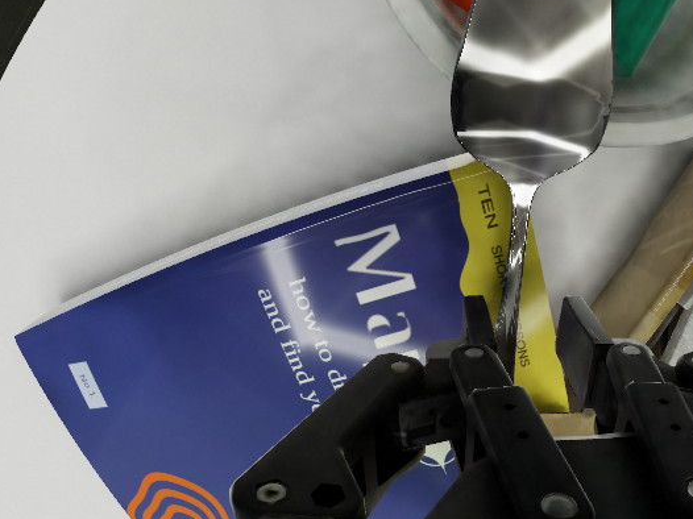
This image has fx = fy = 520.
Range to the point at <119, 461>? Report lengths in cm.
23.7

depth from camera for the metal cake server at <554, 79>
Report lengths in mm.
136

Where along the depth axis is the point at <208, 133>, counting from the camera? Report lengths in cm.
22.4

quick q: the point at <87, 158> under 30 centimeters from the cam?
Yes

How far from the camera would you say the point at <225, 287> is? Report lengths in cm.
19.7

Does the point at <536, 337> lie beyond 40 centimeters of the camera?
No

